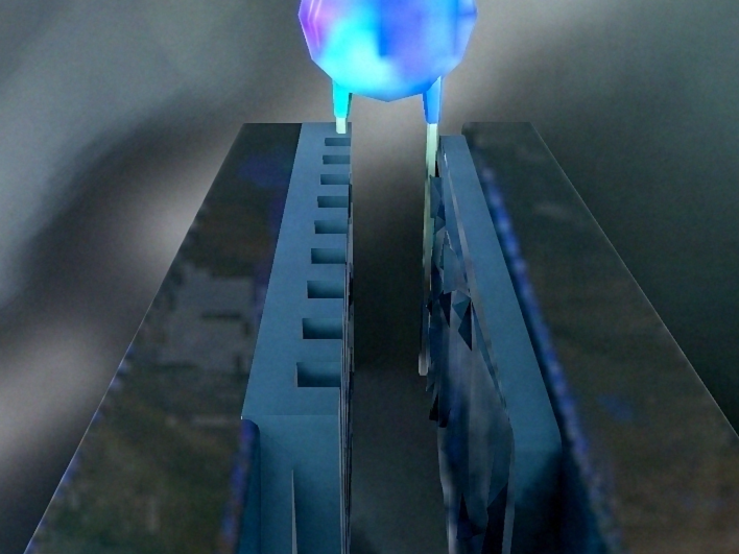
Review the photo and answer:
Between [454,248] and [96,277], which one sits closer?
[454,248]

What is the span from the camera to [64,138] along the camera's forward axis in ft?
0.52

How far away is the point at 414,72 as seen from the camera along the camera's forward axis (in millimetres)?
64

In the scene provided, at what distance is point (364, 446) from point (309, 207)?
0.11 metres

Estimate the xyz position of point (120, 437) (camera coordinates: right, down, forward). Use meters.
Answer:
(-0.010, 0.006, 0.035)

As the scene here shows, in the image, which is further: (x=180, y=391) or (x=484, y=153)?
(x=484, y=153)

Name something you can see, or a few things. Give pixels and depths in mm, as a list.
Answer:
- blue component (342, 14): 62 mm

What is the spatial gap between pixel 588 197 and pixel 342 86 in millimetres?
82

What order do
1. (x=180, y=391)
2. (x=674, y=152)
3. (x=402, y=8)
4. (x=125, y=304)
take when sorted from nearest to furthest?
(x=180, y=391), (x=402, y=8), (x=674, y=152), (x=125, y=304)

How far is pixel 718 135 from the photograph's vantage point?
0.13 meters

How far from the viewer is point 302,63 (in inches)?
5.70

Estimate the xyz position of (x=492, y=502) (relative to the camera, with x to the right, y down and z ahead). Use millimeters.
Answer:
(5, 10, 39)

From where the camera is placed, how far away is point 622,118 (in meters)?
0.13

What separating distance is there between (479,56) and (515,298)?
3.84 inches

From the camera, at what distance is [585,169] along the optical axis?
0.451ft

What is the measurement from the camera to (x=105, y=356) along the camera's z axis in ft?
0.56

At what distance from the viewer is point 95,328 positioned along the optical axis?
16.9cm

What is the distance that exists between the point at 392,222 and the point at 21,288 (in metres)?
0.08
